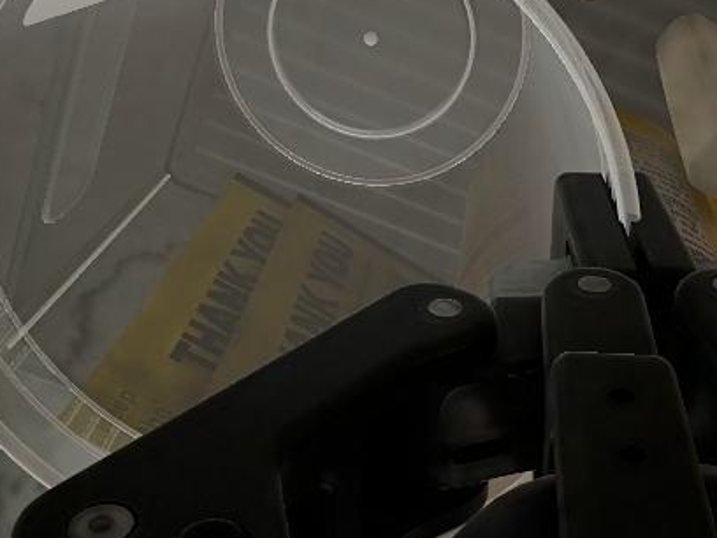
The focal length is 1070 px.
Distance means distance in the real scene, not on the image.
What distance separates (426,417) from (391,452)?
15mm

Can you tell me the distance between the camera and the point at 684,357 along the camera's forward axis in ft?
0.413

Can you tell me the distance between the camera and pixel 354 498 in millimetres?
111

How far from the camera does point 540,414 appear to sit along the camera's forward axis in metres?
0.124

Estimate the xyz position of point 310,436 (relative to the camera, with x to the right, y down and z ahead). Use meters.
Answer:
(-0.005, 0.016, 0.102)

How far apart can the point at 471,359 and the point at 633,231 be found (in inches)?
1.56

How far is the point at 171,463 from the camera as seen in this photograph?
9.6 centimetres

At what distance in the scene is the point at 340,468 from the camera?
0.107 m

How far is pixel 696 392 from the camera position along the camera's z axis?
0.126 meters

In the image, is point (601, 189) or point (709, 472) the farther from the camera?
point (601, 189)

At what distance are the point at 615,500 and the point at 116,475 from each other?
0.043m

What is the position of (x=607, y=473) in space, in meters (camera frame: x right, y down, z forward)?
(0.020, 0.017, 0.086)

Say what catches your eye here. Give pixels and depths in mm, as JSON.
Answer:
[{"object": "beige bar", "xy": [716, 134], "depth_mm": 240}]

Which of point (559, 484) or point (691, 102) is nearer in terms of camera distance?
point (559, 484)

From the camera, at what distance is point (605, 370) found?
0.100m

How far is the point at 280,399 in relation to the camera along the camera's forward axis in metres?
0.105
